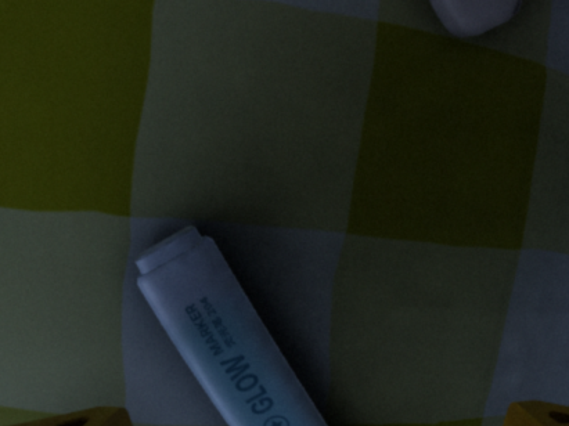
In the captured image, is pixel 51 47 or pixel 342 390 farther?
pixel 342 390

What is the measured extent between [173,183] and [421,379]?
8.9cm

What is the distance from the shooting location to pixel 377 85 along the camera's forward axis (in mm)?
119

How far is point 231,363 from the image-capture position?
113mm

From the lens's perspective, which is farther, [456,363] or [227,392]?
[456,363]

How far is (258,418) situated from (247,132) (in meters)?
0.07

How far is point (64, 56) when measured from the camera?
0.350ft

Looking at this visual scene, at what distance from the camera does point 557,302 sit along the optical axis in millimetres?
138

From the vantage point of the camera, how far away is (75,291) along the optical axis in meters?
0.12

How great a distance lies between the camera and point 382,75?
0.12m

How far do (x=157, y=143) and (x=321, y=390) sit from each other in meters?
0.08

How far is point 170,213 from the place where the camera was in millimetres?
116

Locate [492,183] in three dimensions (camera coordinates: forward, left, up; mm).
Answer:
(128, -58, 9)

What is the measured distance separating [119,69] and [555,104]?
0.396 feet

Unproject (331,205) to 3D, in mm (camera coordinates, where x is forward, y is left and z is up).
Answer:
(122, -12, 2)

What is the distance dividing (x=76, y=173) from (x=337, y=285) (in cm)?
7.1

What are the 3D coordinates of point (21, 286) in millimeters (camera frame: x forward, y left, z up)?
(112, 68, -18)

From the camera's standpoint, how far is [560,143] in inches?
5.12

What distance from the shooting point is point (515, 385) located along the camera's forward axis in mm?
140
